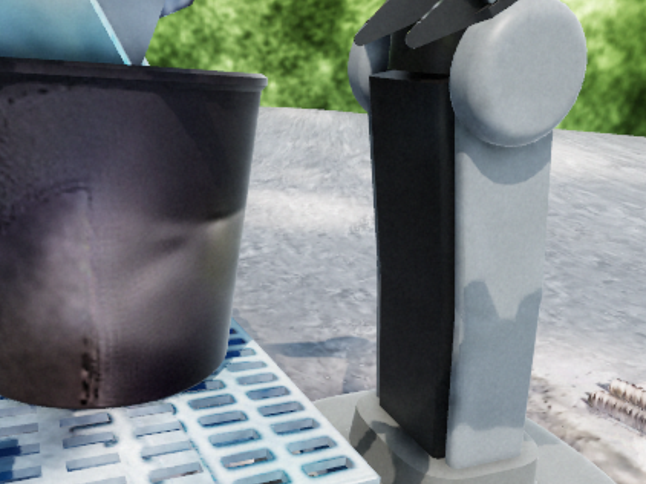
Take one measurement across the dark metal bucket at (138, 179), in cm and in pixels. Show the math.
True size ≈ 17.8 cm
Opposite edges: (59, 408), (81, 61)
Size in the image = √((81 − 59)² + (408 − 61)²) = 348 px
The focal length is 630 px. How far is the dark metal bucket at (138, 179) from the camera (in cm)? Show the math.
Depth = focal length × true size / size in the image = 630 × 17.8 / 348 = 32.2 cm
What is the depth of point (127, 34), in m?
0.270
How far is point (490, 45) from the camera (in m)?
0.586
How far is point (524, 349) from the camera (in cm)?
79.9
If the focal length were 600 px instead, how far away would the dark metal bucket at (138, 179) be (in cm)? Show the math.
Depth = focal length × true size / size in the image = 600 × 17.8 / 348 = 30.7 cm
